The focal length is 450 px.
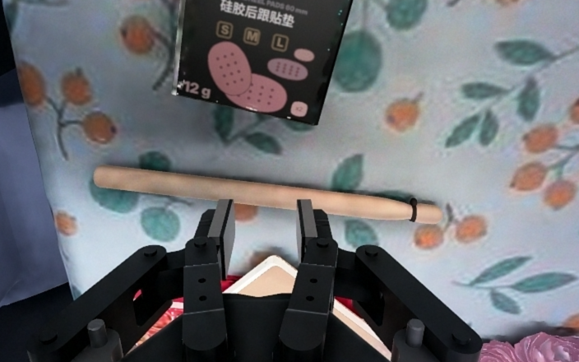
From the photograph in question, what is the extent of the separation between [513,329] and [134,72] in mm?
350

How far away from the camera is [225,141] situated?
11.65 inches

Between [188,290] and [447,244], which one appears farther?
[447,244]

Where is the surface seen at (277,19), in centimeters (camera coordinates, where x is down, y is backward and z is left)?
(-7.3, -20.4, 0.5)

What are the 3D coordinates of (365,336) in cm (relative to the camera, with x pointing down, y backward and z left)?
(12.1, -35.3, -5.9)

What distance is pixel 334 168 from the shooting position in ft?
0.993

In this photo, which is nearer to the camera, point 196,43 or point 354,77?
point 196,43

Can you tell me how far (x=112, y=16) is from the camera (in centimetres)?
25.7

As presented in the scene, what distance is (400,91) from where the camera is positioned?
0.273m

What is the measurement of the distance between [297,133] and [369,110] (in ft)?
0.156

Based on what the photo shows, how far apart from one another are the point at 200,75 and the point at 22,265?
19.86 inches

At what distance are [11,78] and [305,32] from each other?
0.512 m

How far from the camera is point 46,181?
0.320 meters

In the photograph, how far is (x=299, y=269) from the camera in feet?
0.507

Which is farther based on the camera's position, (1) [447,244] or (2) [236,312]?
(1) [447,244]

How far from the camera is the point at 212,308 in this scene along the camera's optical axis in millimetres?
136

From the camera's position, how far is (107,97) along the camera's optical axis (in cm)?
28.3
